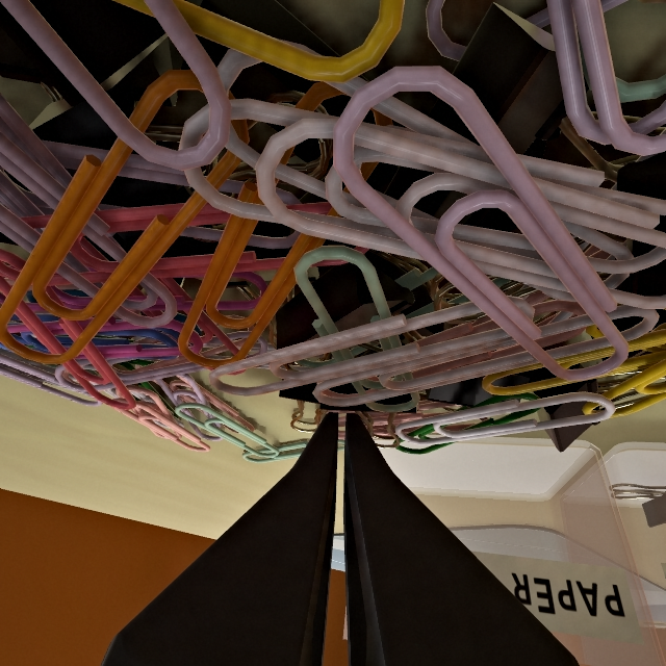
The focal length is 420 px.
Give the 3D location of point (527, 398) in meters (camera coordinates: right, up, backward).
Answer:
(0.037, -0.012, -0.080)

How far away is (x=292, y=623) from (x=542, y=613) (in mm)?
85

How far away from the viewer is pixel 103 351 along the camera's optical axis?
0.08m

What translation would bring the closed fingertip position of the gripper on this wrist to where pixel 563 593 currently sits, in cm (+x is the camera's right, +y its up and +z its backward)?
(5.3, -3.6, 1.5)

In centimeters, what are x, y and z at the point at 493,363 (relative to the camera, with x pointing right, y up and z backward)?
(2.4, -0.5, -6.3)

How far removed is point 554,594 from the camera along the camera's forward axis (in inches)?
4.01

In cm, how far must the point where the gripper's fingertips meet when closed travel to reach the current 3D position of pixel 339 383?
5.3

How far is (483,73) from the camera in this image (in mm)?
37

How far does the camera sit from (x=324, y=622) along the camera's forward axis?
86 millimetres

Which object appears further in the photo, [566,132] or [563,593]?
[563,593]

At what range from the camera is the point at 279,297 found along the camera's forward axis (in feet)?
0.18

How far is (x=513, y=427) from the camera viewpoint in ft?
0.28

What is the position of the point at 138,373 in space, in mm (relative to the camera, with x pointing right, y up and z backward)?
(-45, -9, -97)

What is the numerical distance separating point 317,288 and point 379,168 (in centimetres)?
1.9

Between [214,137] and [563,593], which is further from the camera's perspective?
[563,593]

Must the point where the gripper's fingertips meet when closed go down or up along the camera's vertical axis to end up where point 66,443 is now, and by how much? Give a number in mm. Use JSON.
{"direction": "down", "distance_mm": 21}

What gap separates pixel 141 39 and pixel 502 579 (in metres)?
0.12

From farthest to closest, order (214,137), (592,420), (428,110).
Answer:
(592,420) > (428,110) > (214,137)

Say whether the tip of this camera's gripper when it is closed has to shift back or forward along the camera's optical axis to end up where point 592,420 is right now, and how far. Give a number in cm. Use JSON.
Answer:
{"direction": "back", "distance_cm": 4.1}

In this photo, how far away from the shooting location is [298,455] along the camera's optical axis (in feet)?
0.52

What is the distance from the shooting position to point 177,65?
0.05 metres

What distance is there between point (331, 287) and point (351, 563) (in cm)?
6.6

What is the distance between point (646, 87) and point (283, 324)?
2.01 inches

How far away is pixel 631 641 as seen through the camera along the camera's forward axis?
0.10 metres

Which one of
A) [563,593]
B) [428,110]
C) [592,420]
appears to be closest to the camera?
[428,110]

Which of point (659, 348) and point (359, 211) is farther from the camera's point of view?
point (659, 348)
